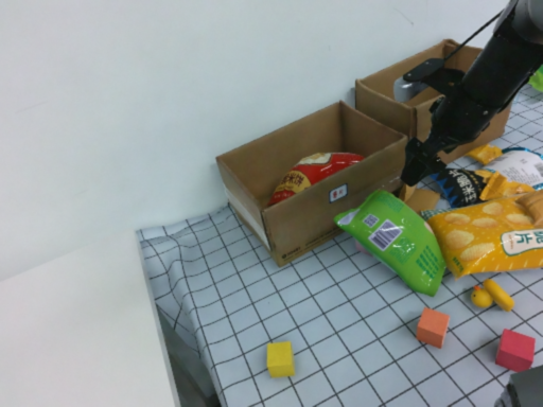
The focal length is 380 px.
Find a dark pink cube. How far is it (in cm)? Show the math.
Position in the image: (522, 357)
Edge pixels: (510, 369), (522, 333)
Apparent span = sqrt((522 - 510)^2 + (369 - 333)^2) = 38 px
Actual span ≈ 4.9 cm
Distance from the camera = focal length * actual span / apparent span = 380 * 4.9 / 38 = 49.0 cm
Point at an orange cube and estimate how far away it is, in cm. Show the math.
Position in the image: (435, 325)
Edge pixels: (427, 343), (437, 311)
Apparent span = sqrt((437 - 427)^2 + (343 - 311)^2) = 34 px
Actual span ≈ 4.7 cm
Distance from the camera = focal length * actual span / apparent span = 380 * 4.7 / 34 = 52.5 cm
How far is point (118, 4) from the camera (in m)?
0.584
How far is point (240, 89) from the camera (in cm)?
74.3
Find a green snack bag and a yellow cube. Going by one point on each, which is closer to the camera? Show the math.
Green snack bag: pixel (392, 220), depth ≈ 60.9 cm
Yellow cube: pixel (283, 365), depth ≈ 52.7 cm
Comparison: 52.7 < 60.9
Closer to the camera: yellow cube
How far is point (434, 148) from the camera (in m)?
0.470
